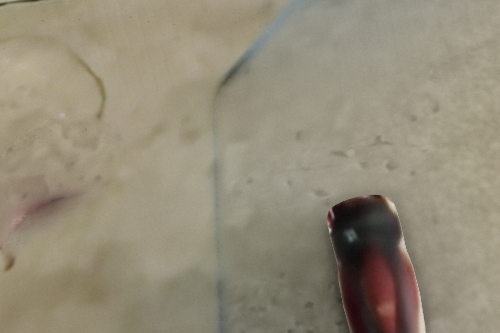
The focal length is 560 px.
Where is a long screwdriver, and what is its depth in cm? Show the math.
Pixel: (388, 267)
Edges: (342, 300), (418, 285)
Size in pixels = √((418 − 342)² + (300 − 285)²) = 77 px
Actual size ≈ 3.2 cm
Distance from the camera = focal length × actual size / size in pixels = 560 × 3.2 / 77 = 23.3 cm
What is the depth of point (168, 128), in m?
0.301
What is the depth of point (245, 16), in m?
0.334
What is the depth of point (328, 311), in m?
0.252
